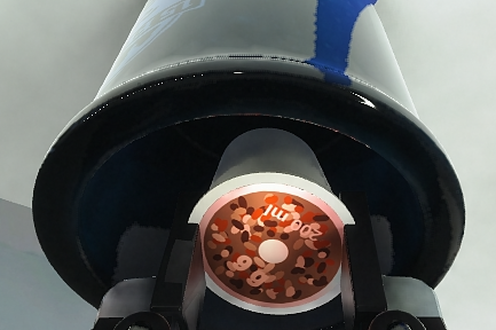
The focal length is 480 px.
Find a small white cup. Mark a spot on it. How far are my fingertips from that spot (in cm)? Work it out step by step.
Where the fingertips would meet: pixel (275, 212), depth ≈ 13.8 cm
Small white cup: pixel (292, 211), depth ≈ 11.8 cm
Forward = object depth - fingertip depth = 11.8 - 13.8 = -2.0 cm
Right of the fingertips ≈ 0.5 cm
Down from the fingertips ≈ -0.2 cm
Straight-line distance = √(forward² + right² + down²) = √((-2.0)² + 0.5² + (-0.2)²) = 2.1 cm
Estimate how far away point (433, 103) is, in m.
0.20
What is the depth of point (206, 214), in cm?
11.9
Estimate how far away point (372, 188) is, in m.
0.16
